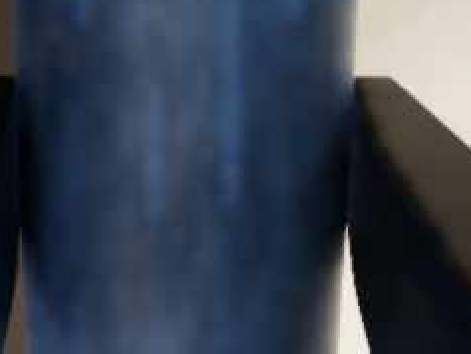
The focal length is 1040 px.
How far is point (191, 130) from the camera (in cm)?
8.6
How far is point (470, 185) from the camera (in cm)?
8.3
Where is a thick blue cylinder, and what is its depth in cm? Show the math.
Pixel: (185, 227)
Opposite edges: (16, 95), (353, 95)
Apparent size = 353 - 16 = 337 px
Physical size ≈ 3.1 cm
Distance = focal length × physical size / apparent size = 1040 × 3.1 / 337 = 9.6 cm
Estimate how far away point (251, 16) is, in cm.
8.4
